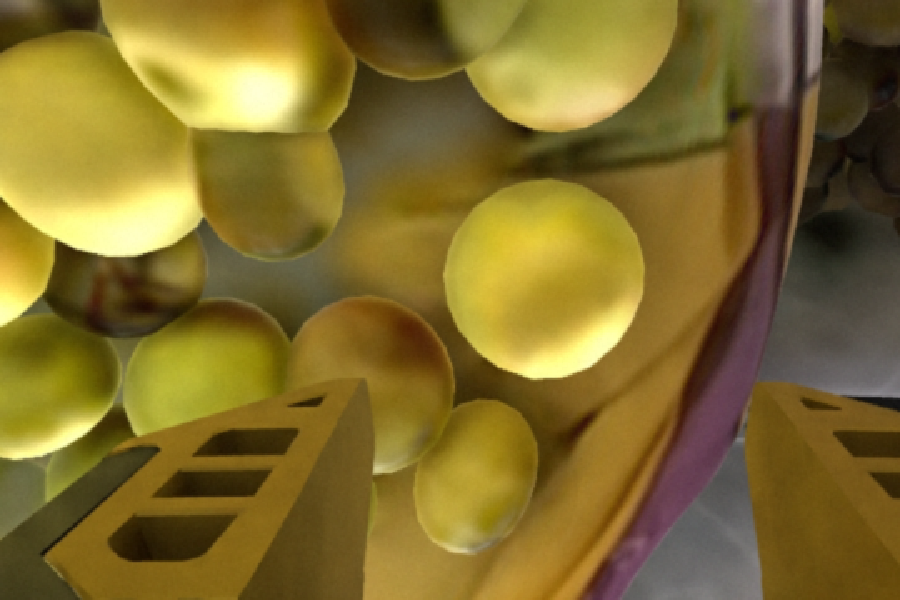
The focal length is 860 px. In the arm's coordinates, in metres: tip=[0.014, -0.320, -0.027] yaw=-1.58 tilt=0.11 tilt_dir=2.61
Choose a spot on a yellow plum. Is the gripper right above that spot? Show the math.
Yellow plum: at (557, 282)
Spot straight below the gripper: (564, 308)
Error right in the picture ≈ -0.001 m
Error up in the picture ≈ 0.004 m
Picture right, in the arm's axes = (cos(yaw), sin(yaw)) = (cos(-1.58), sin(-1.58)) = (-0.009, -1.000)
Picture up, in the arm's axes = (-sin(yaw), cos(yaw)) = (1.000, -0.009)
Move = error right × picture right + error up × picture up = -0.001 × (-0.009, -1.000) + 0.004 × (1.000, -0.009) = (0.004, 0.001) m
Target = tip + move = (0.014, -0.320) + (0.004, 0.001) = (0.018, -0.319) m
Distance to move = √(0.004² + 0.001²) = 0.004 m
Lined up (within 0.02 m)? 0.004 < 0.02, so yes
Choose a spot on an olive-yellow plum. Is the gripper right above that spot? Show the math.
Olive-yellow plum: at (265, 190)
Spot straight below the gripper: (564, 308)
Error right in the picture ≈ -0.046 m
Error up in the picture ≈ 0.029 m
Picture right, in the arm's axes = (cos(yaw), sin(yaw)) = (cos(-1.58), sin(-1.58)) = (-0.009, -1.000)
Picture up, in the arm's axes = (-sin(yaw), cos(yaw)) = (1.000, -0.009)
Move = error right × picture right + error up × picture up = -0.046 × (-0.009, -1.000) + 0.029 × (1.000, -0.009) = (0.029, 0.046) m
Target = tip + move = (0.014, -0.320) + (0.029, 0.046) = (0.043, -0.274) m
Distance to move = √(0.029² + 0.046²) = 0.054 m
Lined up (within 0.02 m)? 0.054 ≥ 0.02, so no
